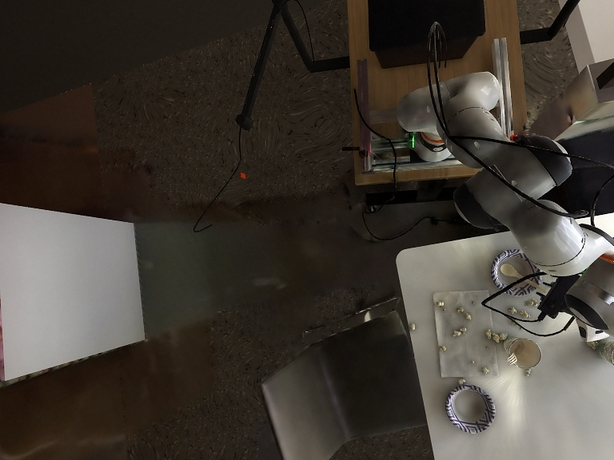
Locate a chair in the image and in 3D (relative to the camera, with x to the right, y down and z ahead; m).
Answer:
[352,396], at (0.199, 0.735, 1.624)

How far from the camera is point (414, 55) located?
129.9 centimetres

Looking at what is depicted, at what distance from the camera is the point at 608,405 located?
1.128 m

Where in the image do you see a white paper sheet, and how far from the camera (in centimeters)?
(460, 365), 123.7 centimeters

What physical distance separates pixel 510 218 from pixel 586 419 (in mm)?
870

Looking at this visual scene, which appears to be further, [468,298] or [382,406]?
[382,406]

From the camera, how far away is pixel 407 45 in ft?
3.949

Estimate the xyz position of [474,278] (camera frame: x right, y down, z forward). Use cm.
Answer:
(56.8, 16.4, 125.0)

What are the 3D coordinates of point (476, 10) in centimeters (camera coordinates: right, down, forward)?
(53.2, -69.0, 116.0)

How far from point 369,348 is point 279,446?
1.777 ft

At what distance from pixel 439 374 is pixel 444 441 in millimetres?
217

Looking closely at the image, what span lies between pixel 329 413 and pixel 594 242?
4.098ft

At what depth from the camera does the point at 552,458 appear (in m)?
1.152

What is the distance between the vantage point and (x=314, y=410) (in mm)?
1519

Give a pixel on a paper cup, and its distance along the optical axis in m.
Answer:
(529,357), 1.137 m

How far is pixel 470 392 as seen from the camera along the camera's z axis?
4.012 ft

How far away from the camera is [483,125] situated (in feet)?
2.380

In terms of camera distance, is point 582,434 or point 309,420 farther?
point 309,420

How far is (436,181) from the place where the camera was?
145.8cm

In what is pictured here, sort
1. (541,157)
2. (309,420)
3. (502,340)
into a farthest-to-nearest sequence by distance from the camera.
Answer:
(309,420) > (502,340) > (541,157)

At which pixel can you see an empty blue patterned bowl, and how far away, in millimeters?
(460, 410), 1226 millimeters
